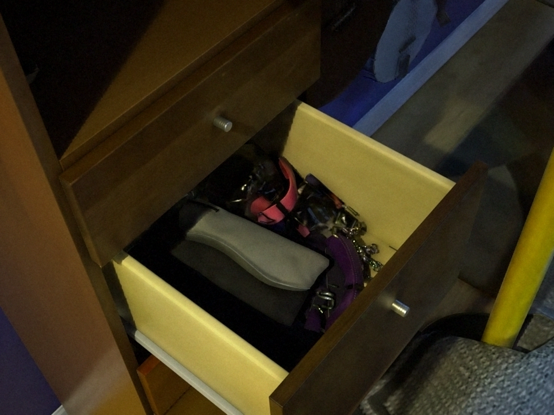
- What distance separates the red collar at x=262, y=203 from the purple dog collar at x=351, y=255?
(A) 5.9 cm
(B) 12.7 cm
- (B) 12.7 cm
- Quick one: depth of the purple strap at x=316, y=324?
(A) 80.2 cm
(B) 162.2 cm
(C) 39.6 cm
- (A) 80.2 cm
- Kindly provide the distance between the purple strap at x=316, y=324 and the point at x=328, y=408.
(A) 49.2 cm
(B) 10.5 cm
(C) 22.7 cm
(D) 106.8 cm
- (B) 10.5 cm
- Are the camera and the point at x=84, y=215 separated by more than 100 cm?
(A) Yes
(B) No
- (B) No
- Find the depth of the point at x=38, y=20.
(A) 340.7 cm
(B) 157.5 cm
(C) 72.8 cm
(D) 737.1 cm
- (C) 72.8 cm
